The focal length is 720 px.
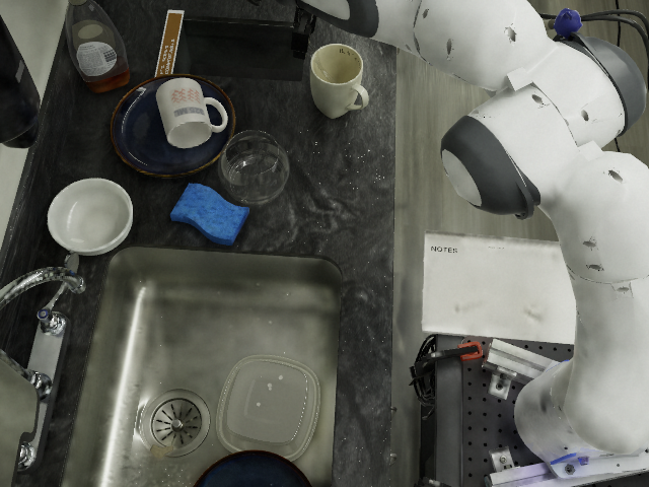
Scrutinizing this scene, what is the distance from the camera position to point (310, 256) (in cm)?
122.6

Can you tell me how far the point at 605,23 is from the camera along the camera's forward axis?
261.6cm

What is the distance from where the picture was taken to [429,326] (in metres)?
1.292

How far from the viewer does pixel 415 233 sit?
221.8cm

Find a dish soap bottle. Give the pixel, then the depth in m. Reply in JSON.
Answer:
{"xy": [100, 45], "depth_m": 1.255}

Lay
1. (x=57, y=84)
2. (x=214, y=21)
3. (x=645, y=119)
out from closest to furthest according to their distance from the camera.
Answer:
(x=57, y=84) < (x=214, y=21) < (x=645, y=119)

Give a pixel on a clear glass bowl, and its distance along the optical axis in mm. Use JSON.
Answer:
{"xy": [248, 157], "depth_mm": 1295}

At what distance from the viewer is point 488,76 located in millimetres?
709

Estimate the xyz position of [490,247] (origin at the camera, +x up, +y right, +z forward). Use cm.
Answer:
(-0.7, 31.5, 136.5)

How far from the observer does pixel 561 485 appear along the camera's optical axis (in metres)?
1.132

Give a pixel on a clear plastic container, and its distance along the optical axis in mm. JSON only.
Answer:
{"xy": [277, 417], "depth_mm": 1196}

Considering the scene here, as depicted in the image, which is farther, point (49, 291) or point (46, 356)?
point (49, 291)

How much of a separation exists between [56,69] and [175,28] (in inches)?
10.87

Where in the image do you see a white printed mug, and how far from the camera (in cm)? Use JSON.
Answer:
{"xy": [190, 105], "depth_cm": 124.4}

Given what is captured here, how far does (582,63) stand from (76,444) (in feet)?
2.928

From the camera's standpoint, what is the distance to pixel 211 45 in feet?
4.997

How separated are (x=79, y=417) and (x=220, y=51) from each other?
81.5cm

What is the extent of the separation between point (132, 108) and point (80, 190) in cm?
19.9

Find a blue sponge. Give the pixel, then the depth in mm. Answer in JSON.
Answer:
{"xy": [221, 212], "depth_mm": 1226}

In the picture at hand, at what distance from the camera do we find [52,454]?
3.509 feet

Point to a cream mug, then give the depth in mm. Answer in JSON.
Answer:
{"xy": [335, 99], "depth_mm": 1280}

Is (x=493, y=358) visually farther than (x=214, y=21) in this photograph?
No

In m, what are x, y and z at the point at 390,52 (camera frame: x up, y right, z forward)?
(0.377, 0.131, 1.422)
